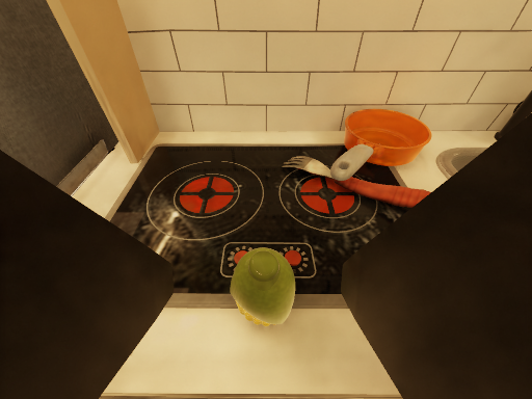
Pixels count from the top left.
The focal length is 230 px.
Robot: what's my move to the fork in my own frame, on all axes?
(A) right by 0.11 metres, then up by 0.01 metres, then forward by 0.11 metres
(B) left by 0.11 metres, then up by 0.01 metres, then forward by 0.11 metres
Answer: A
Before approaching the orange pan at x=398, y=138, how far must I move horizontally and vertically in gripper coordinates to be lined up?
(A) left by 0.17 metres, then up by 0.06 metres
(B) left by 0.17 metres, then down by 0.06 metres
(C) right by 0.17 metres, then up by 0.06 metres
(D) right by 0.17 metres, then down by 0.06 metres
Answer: C
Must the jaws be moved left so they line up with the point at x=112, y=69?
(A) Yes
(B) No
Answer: A
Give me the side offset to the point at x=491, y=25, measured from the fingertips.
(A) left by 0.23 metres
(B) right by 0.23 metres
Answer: B
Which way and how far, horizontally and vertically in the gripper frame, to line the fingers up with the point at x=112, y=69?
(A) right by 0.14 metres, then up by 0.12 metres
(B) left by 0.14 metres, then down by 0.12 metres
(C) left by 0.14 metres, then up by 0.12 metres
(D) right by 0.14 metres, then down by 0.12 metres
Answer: C
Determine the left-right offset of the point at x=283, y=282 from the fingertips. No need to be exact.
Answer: Right by 0.01 metres.
